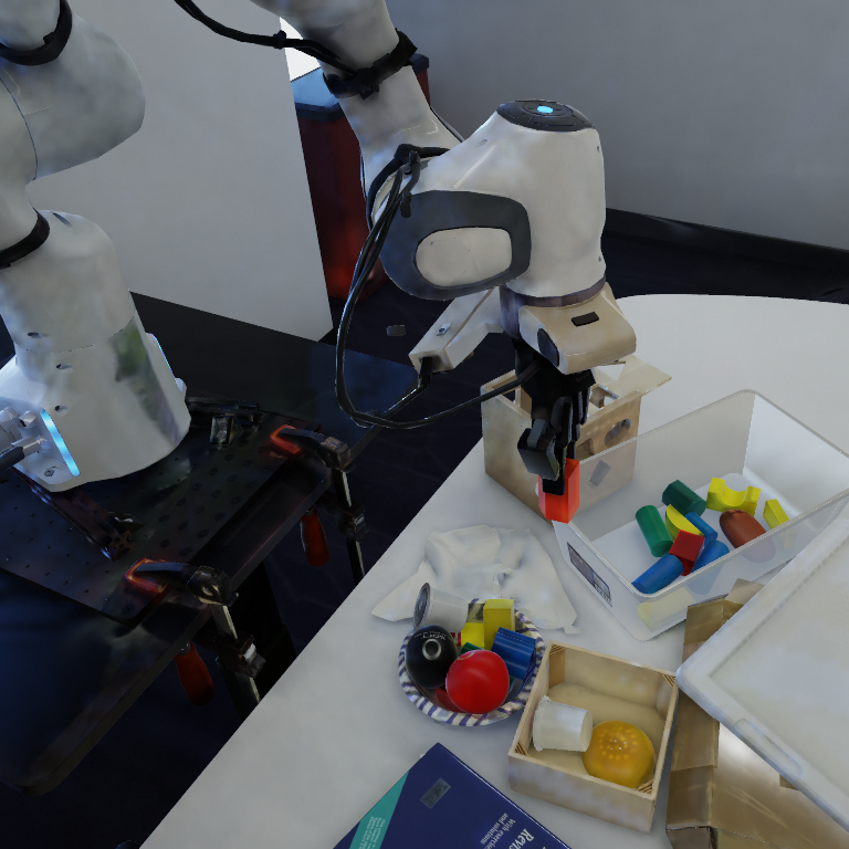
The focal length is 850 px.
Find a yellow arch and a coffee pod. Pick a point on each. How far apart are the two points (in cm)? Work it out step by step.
Yellow arch: pixel (719, 488), depth: about 105.5 cm
Coffee pod: pixel (563, 721), depth: about 79.3 cm
Offset across the image: about 29.1 cm
Depth offset = 105.5 - 79.3 = 26.2 cm
Straight-line distance = sqrt(offset across the image^2 + depth offset^2) = sqrt(29.1^2 + 26.2^2) = 39.2 cm
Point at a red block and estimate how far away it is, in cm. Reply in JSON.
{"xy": [568, 501], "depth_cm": 82.2}
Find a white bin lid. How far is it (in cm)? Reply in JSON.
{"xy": [824, 662], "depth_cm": 83.2}
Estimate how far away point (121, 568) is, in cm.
80.5
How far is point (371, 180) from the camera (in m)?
0.668
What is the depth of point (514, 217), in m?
0.602
